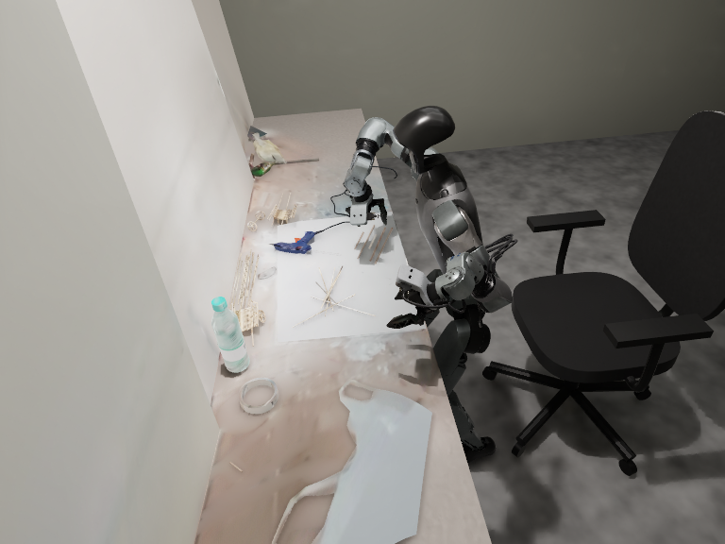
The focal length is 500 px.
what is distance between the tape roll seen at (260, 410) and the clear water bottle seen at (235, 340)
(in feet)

Best guess: 0.6 ft.

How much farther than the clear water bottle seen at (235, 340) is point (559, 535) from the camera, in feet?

Point (559, 535) sits 1.4 ft further back.

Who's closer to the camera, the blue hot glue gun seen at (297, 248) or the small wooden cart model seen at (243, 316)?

Going with the small wooden cart model.

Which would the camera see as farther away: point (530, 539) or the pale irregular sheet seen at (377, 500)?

Point (530, 539) is further away.

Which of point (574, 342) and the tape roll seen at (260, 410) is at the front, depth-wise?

The tape roll seen at (260, 410) is nearer the lens.

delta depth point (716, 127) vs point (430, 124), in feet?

By about 1.0 ft.

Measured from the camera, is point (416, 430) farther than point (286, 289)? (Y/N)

N

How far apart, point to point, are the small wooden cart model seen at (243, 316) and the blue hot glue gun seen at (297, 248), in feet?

approx 1.1 ft

